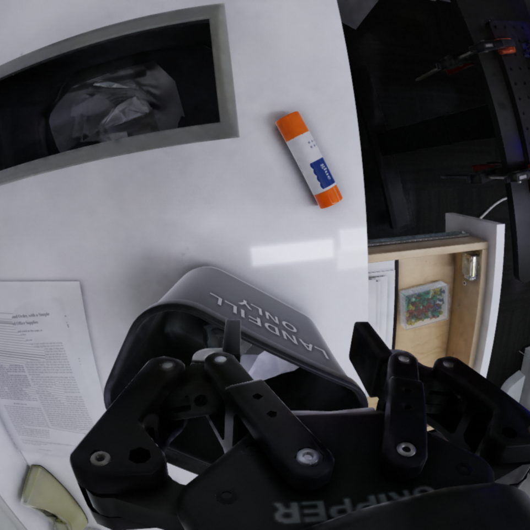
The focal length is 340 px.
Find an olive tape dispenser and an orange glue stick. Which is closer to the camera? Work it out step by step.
Olive tape dispenser: pixel (68, 517), depth ≈ 45.6 cm
Orange glue stick: pixel (324, 198), depth ≈ 33.5 cm
Compare the depths: 33.5 < 45.6
Closer: orange glue stick
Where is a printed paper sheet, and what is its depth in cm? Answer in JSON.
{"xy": [19, 404], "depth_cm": 43.1}
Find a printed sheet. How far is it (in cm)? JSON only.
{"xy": [9, 295], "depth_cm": 38.5}
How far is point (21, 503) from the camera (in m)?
0.40
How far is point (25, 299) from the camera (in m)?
0.39
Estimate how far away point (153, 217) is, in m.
0.36
